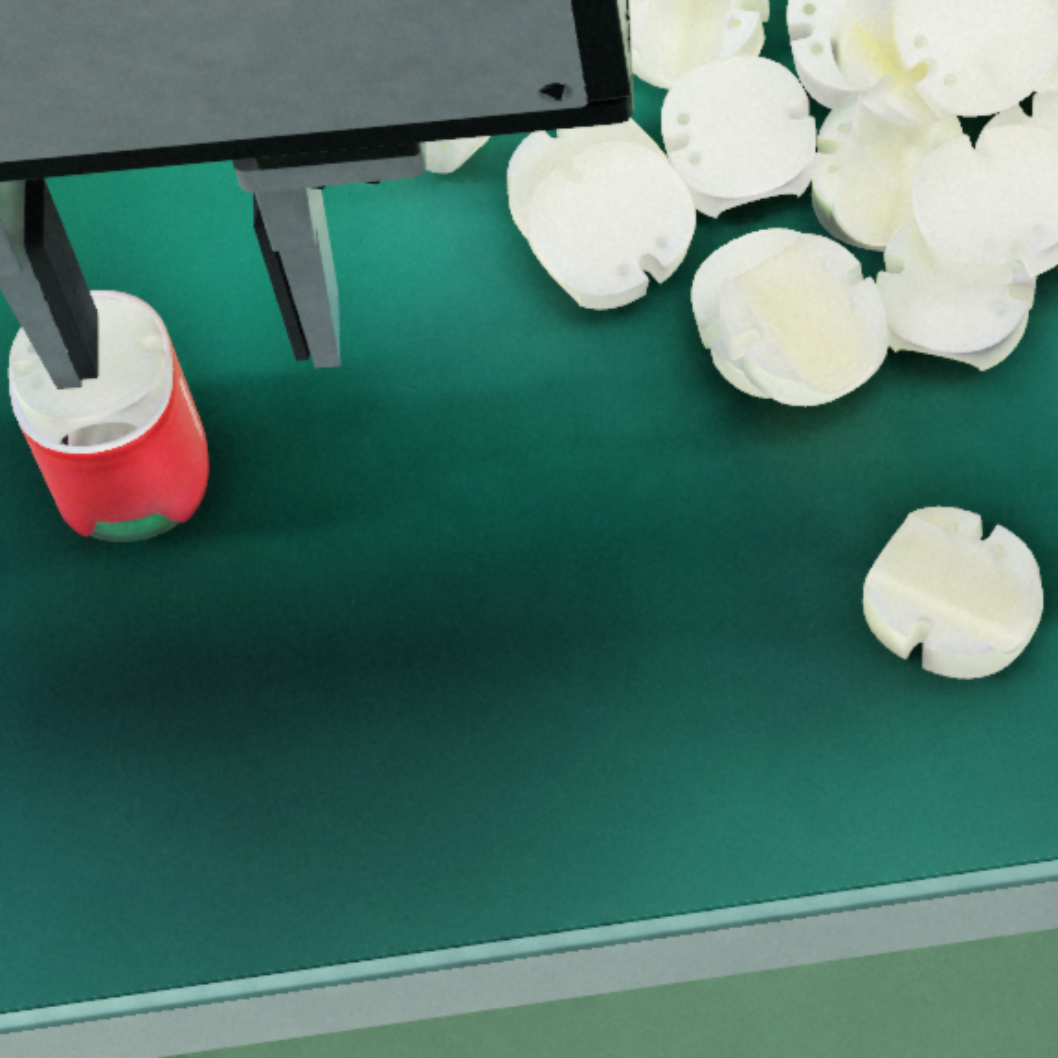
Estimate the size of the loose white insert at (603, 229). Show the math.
Real size ≈ 2.8 cm
Edges: (547, 270), (679, 176)
Size in the image = √((679 − 547)² + (270 − 176)²) = 162 px
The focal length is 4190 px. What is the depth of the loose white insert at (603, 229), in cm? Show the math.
Depth = focal length × real size / size in the image = 4190 × 2.8 / 162 = 72.4 cm
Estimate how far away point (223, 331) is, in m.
0.73
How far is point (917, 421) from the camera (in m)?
0.69
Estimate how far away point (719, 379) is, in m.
0.70
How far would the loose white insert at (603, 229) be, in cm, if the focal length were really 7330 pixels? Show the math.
Depth = focal length × real size / size in the image = 7330 × 2.8 / 162 = 126.7 cm
